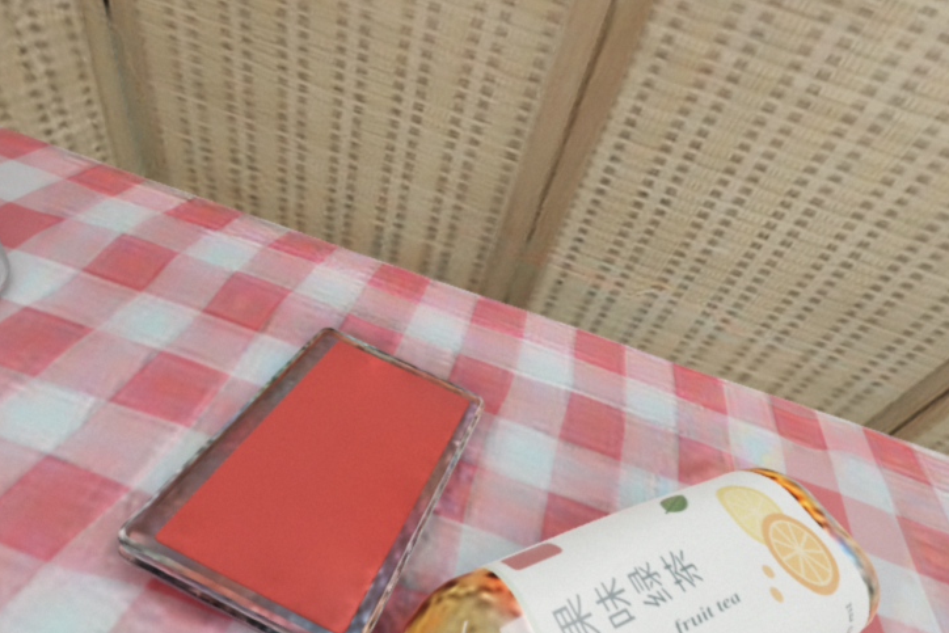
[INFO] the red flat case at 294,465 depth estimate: 0.187 meters.
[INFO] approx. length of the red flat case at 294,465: 0.122 meters.
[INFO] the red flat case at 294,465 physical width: 0.084 meters.
